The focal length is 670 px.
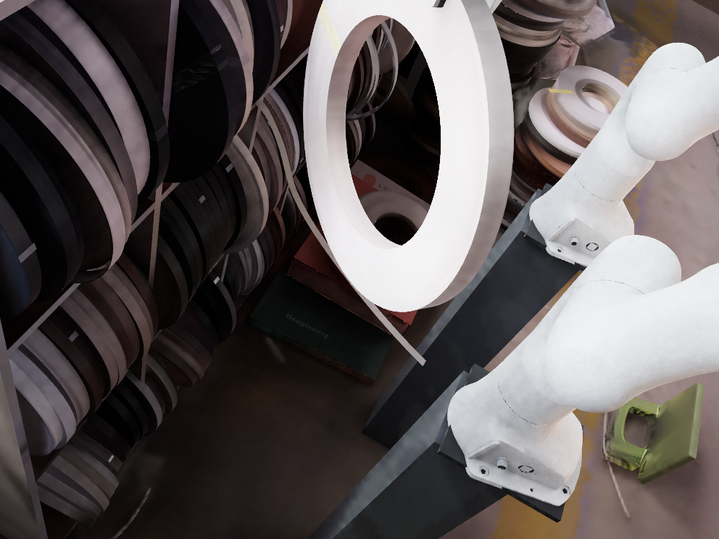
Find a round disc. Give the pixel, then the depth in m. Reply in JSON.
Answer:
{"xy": [101, 182], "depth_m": 0.758}

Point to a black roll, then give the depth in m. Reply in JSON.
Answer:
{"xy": [176, 214], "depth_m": 1.271}

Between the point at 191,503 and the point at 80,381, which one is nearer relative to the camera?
the point at 80,381

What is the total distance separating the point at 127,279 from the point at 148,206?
178 millimetres

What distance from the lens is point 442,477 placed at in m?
1.072

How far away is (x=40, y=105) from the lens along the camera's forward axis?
70.7 centimetres

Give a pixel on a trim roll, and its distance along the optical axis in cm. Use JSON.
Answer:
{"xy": [380, 266], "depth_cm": 78.8}

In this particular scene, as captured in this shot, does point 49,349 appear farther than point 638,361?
Yes

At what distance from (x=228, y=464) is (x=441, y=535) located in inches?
36.97

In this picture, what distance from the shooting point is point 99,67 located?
771 millimetres

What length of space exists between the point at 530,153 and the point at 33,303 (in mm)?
1964

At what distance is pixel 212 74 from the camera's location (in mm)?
885

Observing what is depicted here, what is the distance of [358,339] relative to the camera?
91.02 inches

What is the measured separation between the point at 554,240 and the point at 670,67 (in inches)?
14.65

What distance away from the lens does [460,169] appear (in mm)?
625

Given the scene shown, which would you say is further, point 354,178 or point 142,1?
point 354,178

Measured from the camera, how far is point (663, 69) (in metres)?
1.062

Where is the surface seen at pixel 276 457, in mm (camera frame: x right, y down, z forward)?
(-253, 574, 2044)

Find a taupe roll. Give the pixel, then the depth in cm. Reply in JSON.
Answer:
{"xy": [267, 150], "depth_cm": 148.8}

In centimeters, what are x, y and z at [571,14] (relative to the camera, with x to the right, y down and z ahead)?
(68.8, -83.0, 217.7)

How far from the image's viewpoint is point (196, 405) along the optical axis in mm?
2064
